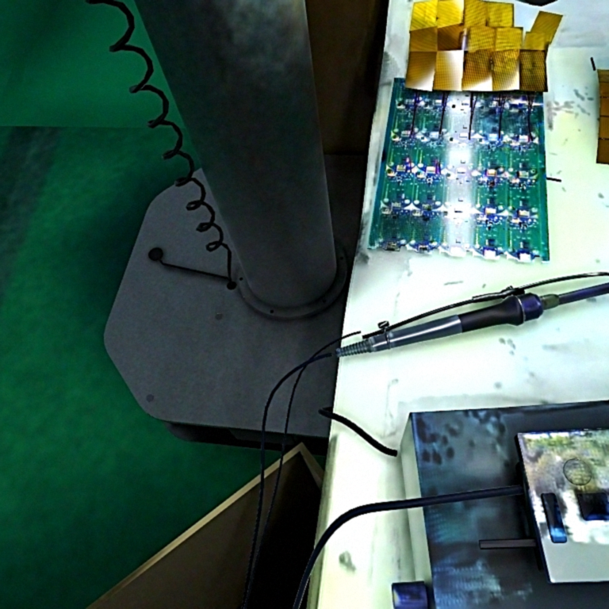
The camera depth at the black cord at (244, 595) is 16.5 inches.
Of the spot at pixel (118, 413) and the green circuit board at (530, 206), the one sitting further away is the spot at pixel (118, 413).
For the black hose at (498, 491) versus the black soldering iron at (513, 311), the deeper object is the black soldering iron.
The distance from the camera to the spot at pixel (50, 97) is 74.4 inches.
